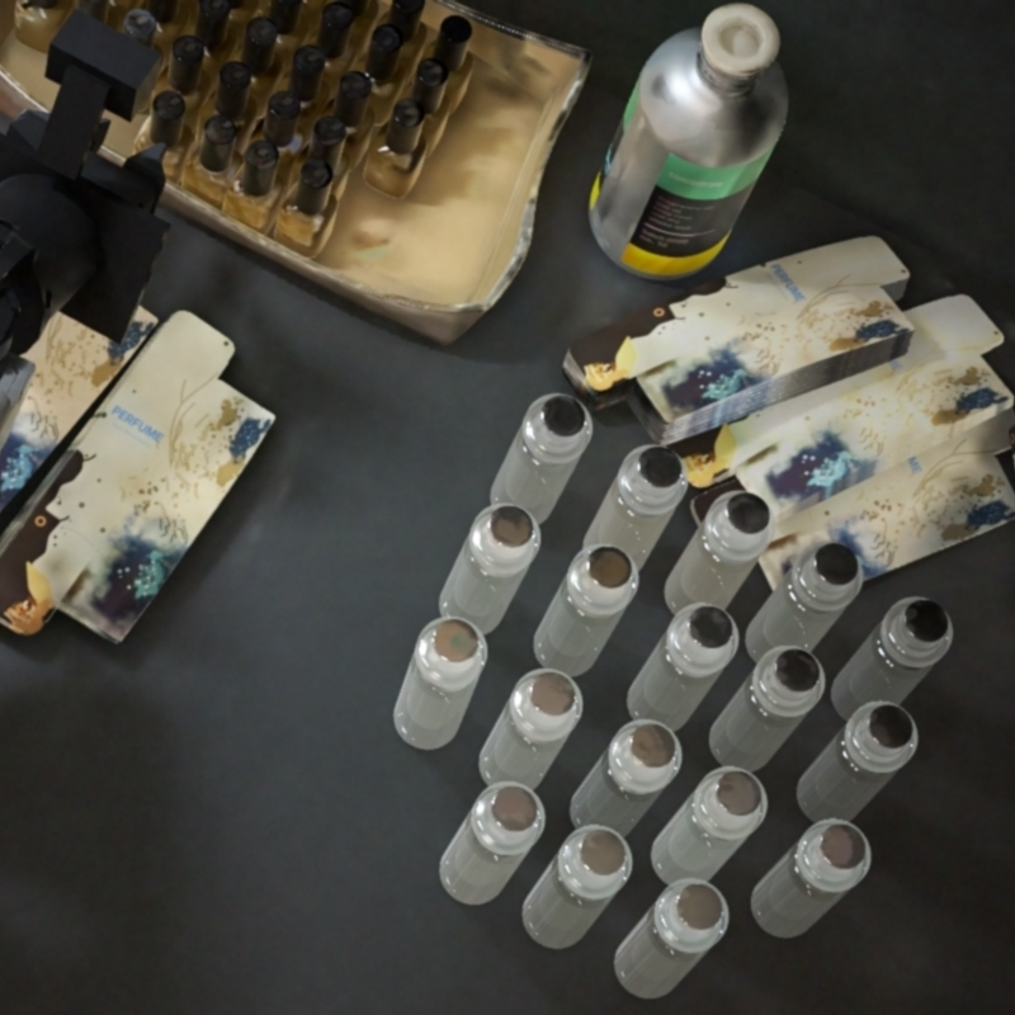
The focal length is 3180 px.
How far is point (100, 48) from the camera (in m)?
1.338
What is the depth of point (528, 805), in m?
1.354
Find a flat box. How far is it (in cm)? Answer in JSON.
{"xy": [702, 378], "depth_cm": 152.0}
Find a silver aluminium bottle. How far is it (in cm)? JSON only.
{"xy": [709, 154], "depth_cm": 145.4}
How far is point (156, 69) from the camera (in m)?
1.347
